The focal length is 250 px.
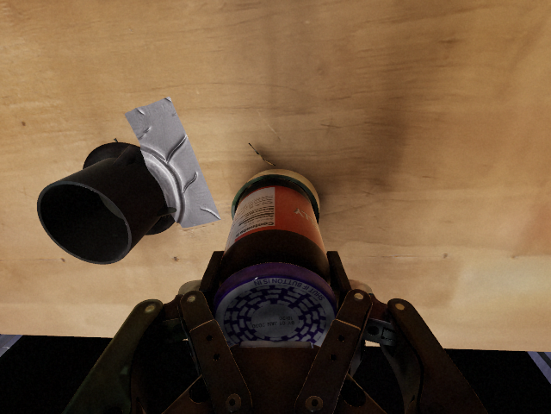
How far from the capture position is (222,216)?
10.46 inches

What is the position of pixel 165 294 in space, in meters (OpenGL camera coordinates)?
(-0.145, -0.115, -0.329)

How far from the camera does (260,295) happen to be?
0.123m

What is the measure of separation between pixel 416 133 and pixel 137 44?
0.788 feet

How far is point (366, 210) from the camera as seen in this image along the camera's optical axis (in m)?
0.246

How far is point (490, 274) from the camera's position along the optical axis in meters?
0.264

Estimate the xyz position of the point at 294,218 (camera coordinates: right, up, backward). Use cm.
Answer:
(1.2, -0.8, -16.2)

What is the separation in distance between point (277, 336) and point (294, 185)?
125 mm

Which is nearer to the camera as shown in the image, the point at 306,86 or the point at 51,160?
the point at 306,86

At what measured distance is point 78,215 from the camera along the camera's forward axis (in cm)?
24.1

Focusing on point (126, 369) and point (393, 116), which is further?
point (393, 116)

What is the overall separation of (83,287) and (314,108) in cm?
37.5

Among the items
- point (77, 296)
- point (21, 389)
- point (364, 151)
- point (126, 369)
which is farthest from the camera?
point (21, 389)

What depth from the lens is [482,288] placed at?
273 mm

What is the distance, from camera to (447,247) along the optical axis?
0.255 metres

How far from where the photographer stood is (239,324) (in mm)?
132

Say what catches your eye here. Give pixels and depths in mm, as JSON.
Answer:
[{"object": "tape roll", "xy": [314, 197], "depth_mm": 220}, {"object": "black holder", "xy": [122, 205], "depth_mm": 198}]

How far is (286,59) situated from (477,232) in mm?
240
